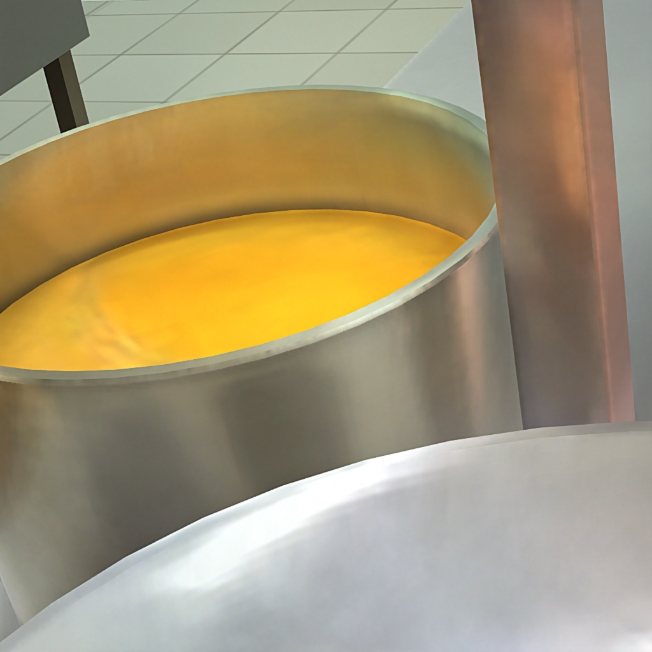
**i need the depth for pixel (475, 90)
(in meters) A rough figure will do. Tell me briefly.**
It's 0.86 metres away.

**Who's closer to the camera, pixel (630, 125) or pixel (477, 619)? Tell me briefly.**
Closer: pixel (477, 619)

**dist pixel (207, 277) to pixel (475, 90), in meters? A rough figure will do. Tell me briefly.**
Somewhere around 0.39 metres.

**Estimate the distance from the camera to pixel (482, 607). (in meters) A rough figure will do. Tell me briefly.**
It's roughly 0.34 metres from the lens.

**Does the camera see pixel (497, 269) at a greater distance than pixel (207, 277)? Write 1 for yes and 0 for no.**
0

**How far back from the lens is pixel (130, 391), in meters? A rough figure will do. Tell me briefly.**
The depth is 0.38 metres.

